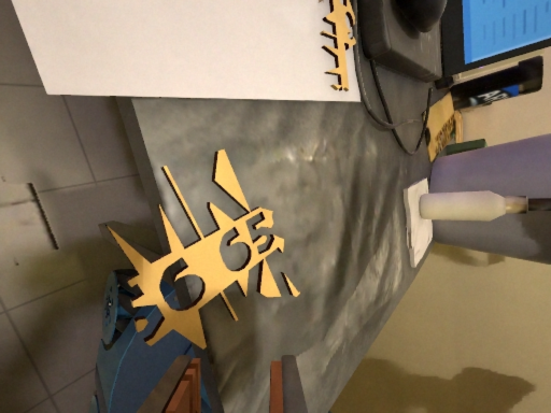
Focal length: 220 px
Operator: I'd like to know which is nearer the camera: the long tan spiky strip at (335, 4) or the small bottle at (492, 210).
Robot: long tan spiky strip
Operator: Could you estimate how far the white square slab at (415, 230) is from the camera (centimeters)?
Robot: 29.4
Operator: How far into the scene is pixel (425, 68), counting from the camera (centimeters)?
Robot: 27.5
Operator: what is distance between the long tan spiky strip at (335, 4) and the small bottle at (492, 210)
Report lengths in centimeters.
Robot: 26.8
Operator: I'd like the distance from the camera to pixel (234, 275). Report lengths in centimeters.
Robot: 10.3
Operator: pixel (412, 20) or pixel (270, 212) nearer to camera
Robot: pixel (270, 212)
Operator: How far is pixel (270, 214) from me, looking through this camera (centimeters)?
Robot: 11.8
